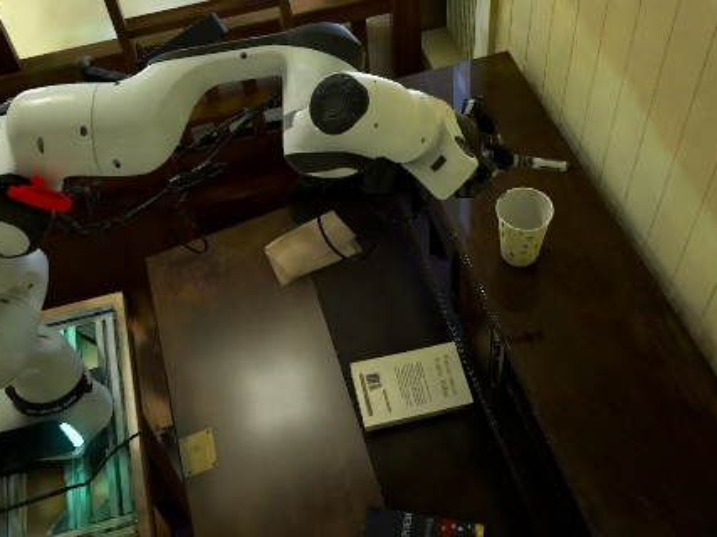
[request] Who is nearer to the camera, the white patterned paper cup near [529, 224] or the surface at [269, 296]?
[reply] white patterned paper cup near [529, 224]
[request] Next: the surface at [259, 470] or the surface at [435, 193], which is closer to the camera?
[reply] surface at [435, 193]
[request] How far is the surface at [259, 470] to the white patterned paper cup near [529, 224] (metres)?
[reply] 0.64
